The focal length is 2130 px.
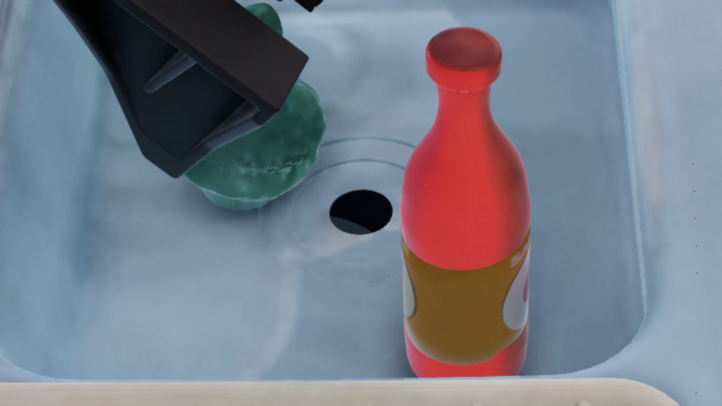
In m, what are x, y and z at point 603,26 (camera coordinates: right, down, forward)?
(0.076, -0.055, 0.671)

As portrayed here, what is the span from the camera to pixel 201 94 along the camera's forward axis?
1.817 feet

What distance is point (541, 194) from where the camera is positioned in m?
0.626

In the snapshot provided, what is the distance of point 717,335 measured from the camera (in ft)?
1.691

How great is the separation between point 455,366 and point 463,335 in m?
0.013

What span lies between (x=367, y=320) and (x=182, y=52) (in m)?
0.105

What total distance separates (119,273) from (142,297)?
1.2cm

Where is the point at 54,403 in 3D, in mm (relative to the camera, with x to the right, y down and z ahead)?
(-72, 47, 501)

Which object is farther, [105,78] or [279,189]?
[105,78]

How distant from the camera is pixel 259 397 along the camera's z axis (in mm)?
498

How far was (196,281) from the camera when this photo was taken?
0.610 m

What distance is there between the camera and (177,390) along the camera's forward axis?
501 millimetres

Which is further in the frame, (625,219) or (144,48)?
(625,219)

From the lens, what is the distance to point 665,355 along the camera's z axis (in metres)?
0.512

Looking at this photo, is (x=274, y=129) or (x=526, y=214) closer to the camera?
(x=526, y=214)

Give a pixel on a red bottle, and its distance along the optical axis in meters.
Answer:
(463, 273), 0.538 meters

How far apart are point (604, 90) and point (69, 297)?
17.6cm

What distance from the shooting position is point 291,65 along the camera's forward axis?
52.6 cm
